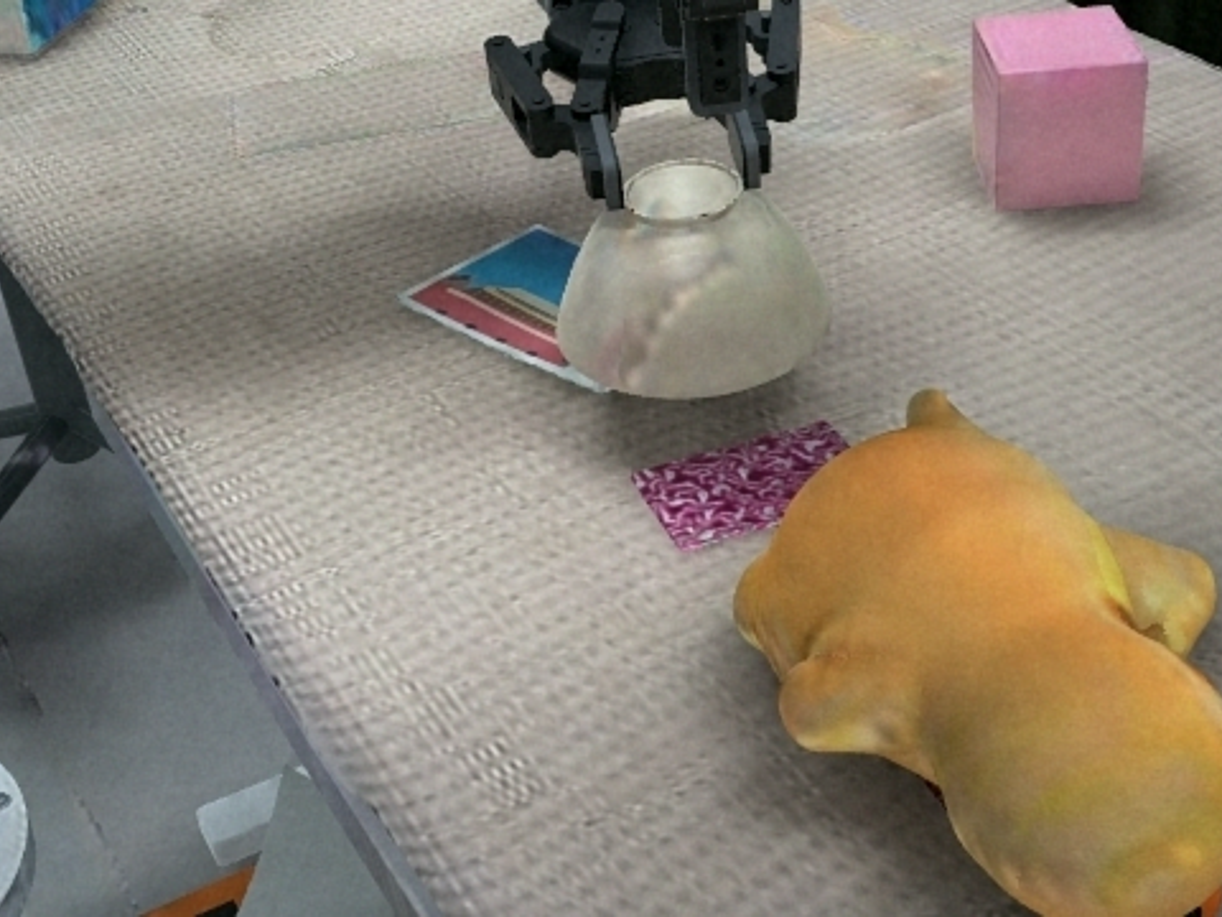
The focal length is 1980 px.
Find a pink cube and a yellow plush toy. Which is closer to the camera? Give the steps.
Pink cube: pixel (1080, 143), depth ≈ 94.1 cm
Yellow plush toy: pixel (1067, 701), depth ≈ 54.4 cm
Compare the depths: 54.4 < 94.1
Answer: yellow plush toy
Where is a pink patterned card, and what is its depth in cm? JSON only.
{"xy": [701, 492], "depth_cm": 78.2}
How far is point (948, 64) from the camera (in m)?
1.112
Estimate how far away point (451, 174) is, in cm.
104.3
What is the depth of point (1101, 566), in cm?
60.0
